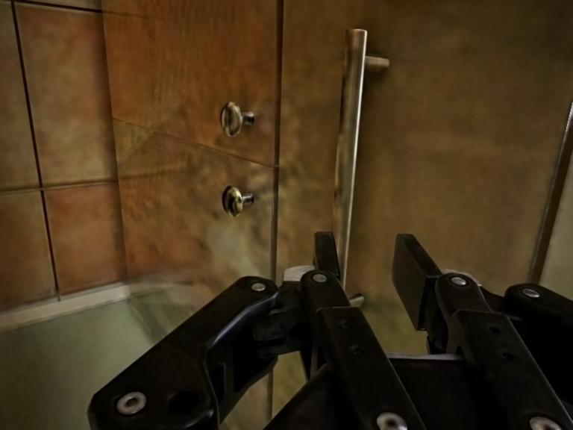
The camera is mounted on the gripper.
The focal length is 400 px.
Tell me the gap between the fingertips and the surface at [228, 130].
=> approximately 22.3 cm
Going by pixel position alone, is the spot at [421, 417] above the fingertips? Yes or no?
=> no
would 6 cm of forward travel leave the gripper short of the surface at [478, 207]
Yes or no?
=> no
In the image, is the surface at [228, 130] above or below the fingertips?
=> above
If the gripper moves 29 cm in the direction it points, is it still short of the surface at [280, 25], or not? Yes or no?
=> no
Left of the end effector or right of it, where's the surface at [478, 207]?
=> right
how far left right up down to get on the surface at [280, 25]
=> left: 3.8 cm; up: 10.6 cm
